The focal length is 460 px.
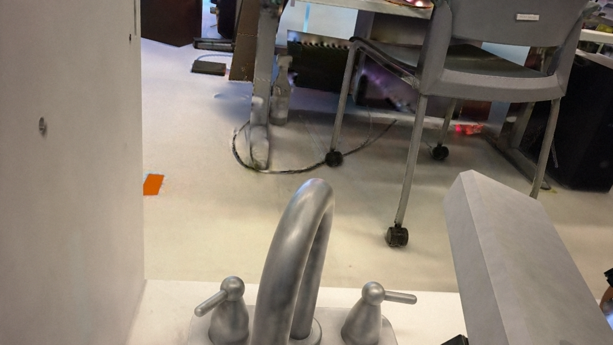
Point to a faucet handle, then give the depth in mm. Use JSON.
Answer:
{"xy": [220, 330], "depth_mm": 318}

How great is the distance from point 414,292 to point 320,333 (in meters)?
0.128

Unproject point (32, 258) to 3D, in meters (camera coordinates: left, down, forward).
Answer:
(0.094, 0.030, 0.158)

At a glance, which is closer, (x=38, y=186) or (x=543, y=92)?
(x=38, y=186)

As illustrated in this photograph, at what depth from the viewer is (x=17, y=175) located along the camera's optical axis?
0.141m

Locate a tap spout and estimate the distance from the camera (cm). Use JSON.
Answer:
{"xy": [304, 210], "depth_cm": 22.5}

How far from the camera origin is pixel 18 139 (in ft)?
0.458

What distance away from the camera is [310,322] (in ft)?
1.076

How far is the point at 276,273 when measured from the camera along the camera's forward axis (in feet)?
0.700

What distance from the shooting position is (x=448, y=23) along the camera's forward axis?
1.071 metres

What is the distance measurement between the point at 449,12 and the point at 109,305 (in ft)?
3.324

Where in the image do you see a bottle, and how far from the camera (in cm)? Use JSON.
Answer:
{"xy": [278, 106], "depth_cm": 182.7}

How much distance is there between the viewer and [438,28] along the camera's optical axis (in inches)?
42.44

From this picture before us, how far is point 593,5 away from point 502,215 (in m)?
1.374

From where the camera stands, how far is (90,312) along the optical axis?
23.5 centimetres

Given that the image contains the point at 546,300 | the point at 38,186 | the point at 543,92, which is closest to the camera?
the point at 546,300

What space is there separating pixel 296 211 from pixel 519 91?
1.128m

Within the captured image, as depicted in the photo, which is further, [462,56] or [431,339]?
[462,56]

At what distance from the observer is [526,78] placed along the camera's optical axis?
1.182 meters

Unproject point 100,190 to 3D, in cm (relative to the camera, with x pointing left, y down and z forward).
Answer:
(10.5, 0.9, 23.3)
